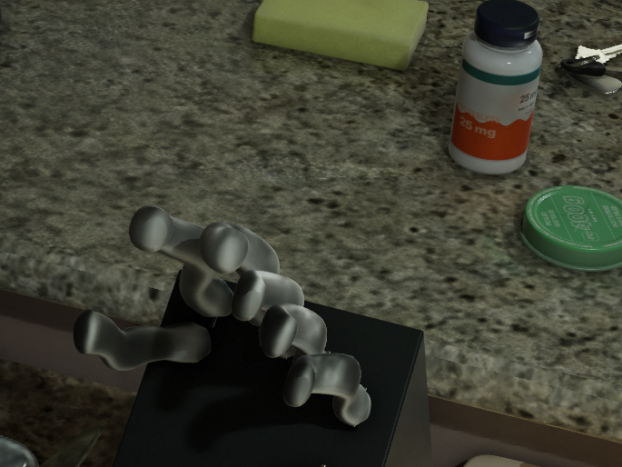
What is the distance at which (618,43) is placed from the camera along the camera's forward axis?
1404 mm

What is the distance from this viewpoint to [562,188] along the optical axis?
120.6cm

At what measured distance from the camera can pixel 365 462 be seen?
90.8cm

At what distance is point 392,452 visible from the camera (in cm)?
92.1

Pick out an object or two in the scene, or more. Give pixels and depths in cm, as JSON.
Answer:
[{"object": "knife", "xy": [148, 235], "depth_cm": 83.1}, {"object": "bottle", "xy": [487, 68], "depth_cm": 119.8}, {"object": "yellow sponge", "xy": [286, 5], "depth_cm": 136.4}]

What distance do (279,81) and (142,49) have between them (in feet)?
0.33

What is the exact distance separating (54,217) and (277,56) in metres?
0.25

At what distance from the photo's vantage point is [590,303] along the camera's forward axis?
3.724 feet

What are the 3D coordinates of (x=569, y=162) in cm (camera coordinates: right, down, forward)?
(16.9, -4.7, 126.4)

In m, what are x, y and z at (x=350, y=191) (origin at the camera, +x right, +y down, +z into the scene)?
(0.025, -0.027, 1.214)

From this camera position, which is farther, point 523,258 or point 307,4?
point 307,4

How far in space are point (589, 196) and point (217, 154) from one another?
0.24 meters

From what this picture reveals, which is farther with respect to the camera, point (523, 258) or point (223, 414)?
point (523, 258)

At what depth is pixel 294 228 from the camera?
1176 millimetres

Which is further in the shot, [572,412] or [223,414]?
[572,412]

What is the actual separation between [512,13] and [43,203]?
312mm

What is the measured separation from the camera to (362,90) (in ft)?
4.33

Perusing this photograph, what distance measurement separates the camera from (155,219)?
0.83m
